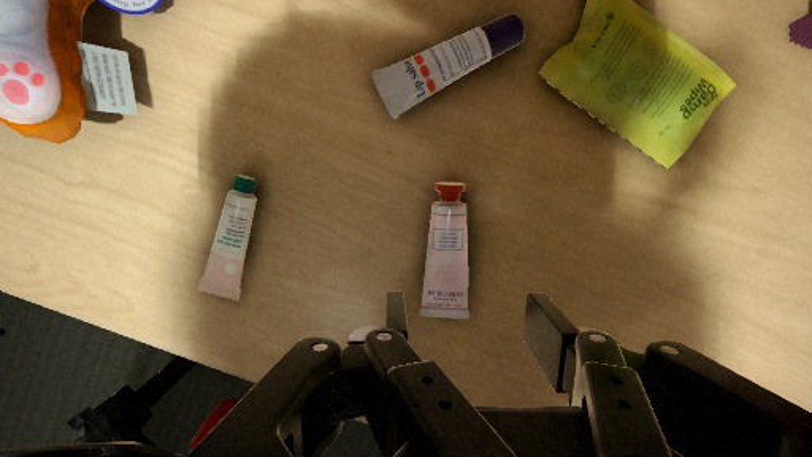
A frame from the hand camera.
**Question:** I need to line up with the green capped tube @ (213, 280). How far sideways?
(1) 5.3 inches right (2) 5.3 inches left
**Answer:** 2

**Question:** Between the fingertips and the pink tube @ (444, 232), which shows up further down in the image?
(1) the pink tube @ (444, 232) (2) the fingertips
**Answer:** 2

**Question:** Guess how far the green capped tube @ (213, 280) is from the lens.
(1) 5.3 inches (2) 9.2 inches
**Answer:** 2

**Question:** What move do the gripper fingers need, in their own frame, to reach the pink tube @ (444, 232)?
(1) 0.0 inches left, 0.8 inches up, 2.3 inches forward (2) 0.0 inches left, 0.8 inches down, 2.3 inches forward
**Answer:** 1

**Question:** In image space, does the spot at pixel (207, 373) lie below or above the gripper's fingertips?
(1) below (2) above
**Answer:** 1

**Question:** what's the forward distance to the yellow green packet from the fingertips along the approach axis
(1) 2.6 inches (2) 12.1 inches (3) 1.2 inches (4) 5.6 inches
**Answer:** 1

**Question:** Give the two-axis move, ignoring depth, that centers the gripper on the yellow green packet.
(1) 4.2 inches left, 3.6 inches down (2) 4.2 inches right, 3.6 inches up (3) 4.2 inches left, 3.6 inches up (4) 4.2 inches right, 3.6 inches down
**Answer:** 2

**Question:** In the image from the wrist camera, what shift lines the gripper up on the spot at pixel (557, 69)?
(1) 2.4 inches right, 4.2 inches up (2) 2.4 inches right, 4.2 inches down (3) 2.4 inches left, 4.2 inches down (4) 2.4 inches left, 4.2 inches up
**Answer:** 1

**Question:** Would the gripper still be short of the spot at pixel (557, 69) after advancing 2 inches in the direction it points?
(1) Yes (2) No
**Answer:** 1

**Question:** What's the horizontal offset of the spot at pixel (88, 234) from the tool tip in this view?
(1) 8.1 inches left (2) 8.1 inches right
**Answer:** 1

